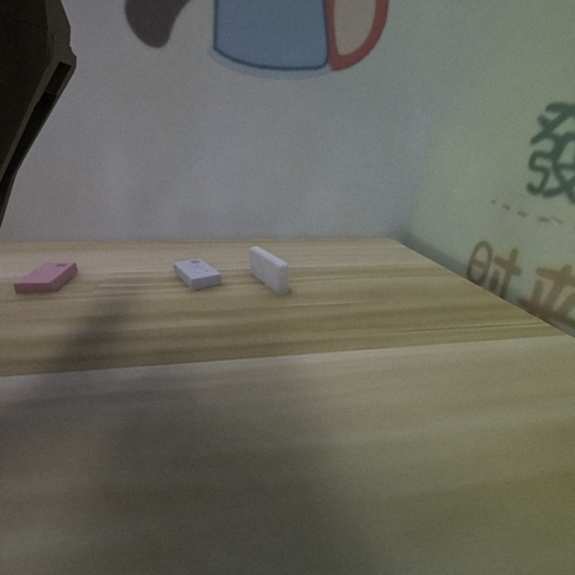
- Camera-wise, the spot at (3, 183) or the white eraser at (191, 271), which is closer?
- the spot at (3, 183)
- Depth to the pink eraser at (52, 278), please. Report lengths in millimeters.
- 237 mm
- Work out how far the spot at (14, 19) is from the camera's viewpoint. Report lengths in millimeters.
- 66 mm
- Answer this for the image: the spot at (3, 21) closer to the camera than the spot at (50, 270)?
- yes
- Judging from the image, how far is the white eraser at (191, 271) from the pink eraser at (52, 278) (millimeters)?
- 96 mm
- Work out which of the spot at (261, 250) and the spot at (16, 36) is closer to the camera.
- the spot at (16, 36)
